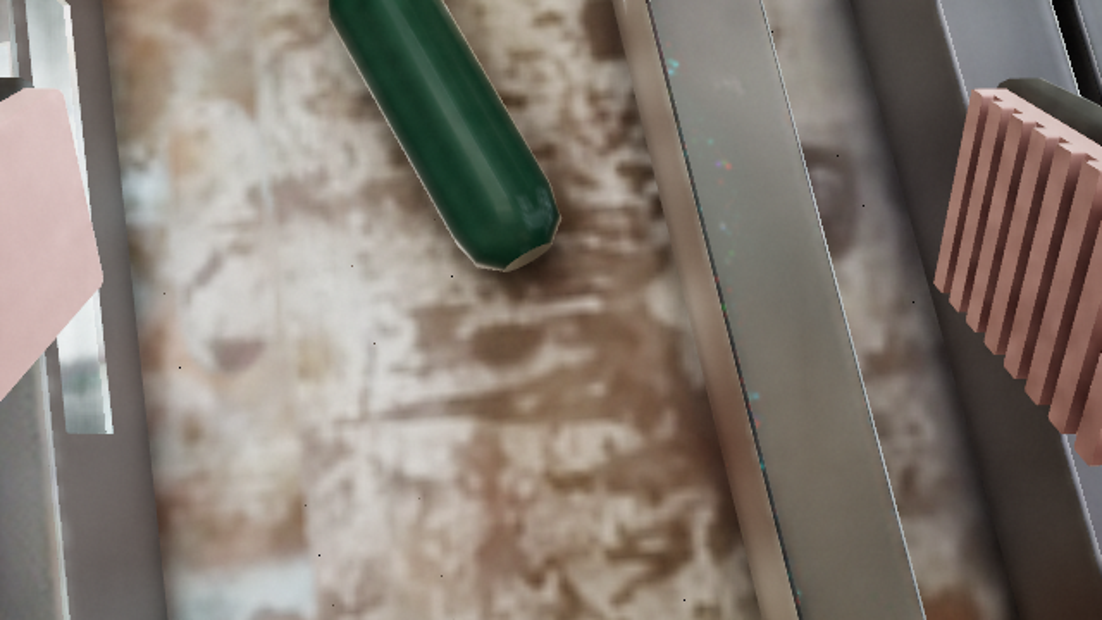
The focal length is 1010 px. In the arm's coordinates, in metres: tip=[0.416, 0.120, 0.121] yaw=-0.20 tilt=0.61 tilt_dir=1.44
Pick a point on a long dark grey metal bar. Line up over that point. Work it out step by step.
Long dark grey metal bar: at (717, 55)
Spot straight below the gripper: (548, 283)
Error right in the picture ≈ 0.029 m
Error up in the picture ≈ 0.029 m
Picture right, in the arm's axes = (cos(yaw), sin(yaw)) = (cos(-0.20), sin(-0.20)) = (0.980, -0.199)
Picture up, in the arm's axes = (-sin(yaw), cos(yaw)) = (0.199, 0.980)
Move = error right · picture right + error up · picture up = 0.029 · (0.980, -0.199) + 0.029 · (0.199, 0.980) = (0.034, 0.023) m
Target = tip + move = (0.416, 0.120) + (0.034, 0.023) = (0.450, 0.143) m
Distance to move = √(0.034² + 0.023²) = 0.041 m
Lined up before the move (within 0.02 m)? 0.041 ≥ 0.02, so no
